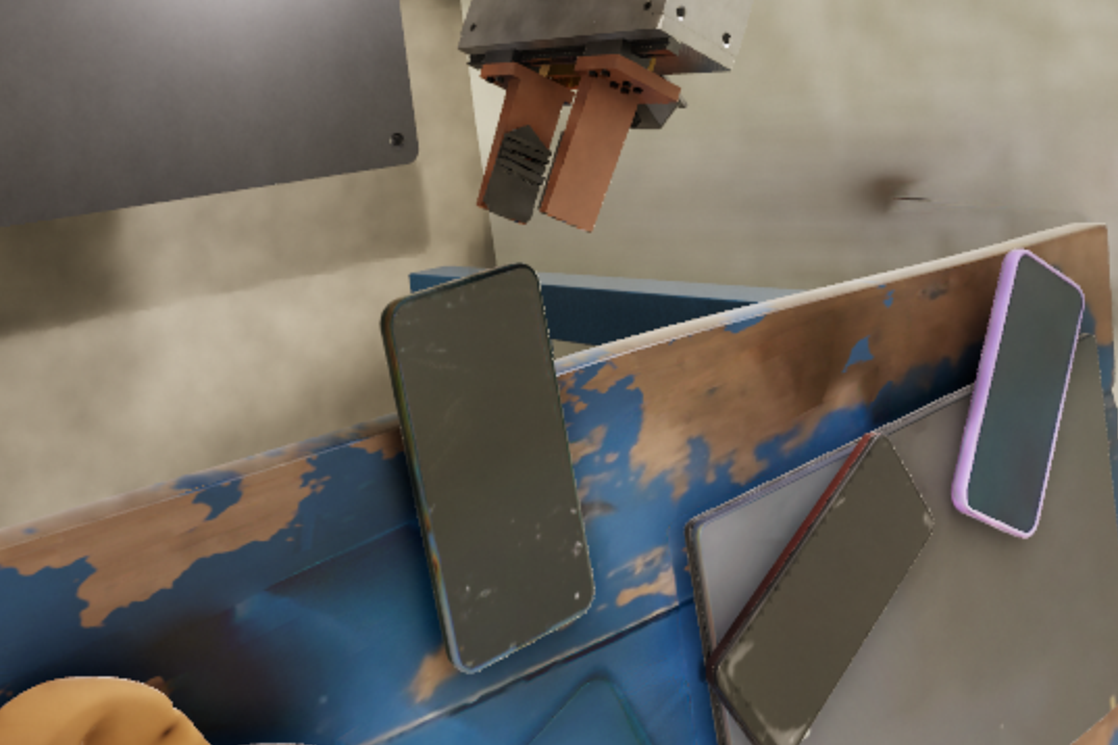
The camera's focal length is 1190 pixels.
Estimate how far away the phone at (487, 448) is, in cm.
52.6
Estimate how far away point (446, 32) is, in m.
1.410
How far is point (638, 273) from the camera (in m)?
1.249
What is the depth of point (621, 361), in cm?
56.3
